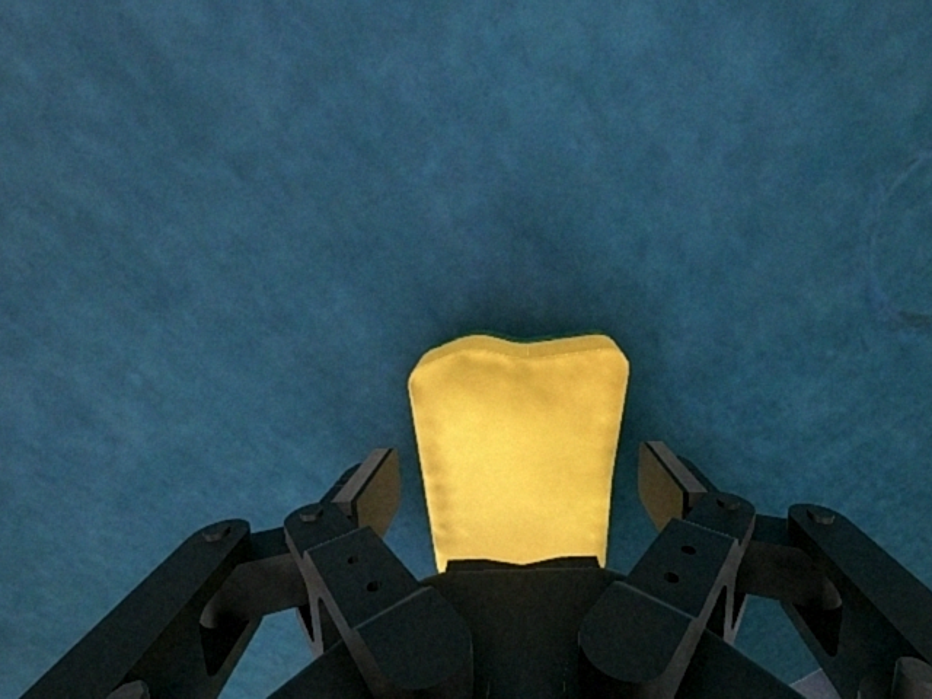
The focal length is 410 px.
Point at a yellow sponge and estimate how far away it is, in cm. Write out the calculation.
Position in the image: (529, 418)
Edge pixels: (419, 451), (617, 446)
Span in the image = sqrt((617 - 419)^2 + (451 - 446)^2) = 198 px
Actual span ≈ 7.1 cm
Depth = focal length * actual span / span in the image = 410 * 7.1 / 198 = 14.7 cm
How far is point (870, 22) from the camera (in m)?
0.128
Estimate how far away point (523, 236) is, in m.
0.148
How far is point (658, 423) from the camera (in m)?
0.172
